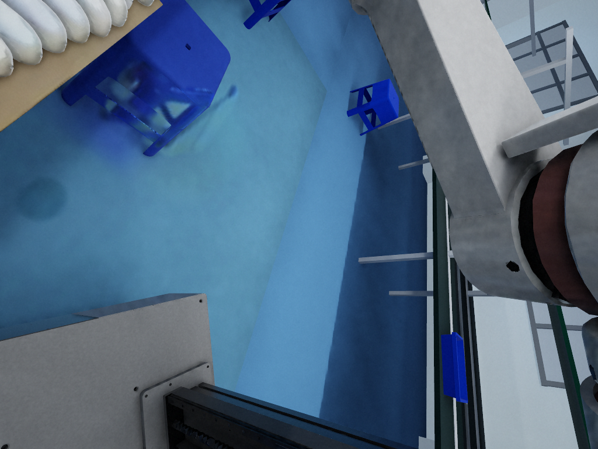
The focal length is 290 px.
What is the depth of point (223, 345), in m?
1.331
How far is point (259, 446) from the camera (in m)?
0.548
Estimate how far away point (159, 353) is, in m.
0.730
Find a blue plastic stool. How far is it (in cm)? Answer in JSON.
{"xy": [160, 65], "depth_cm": 82.1}
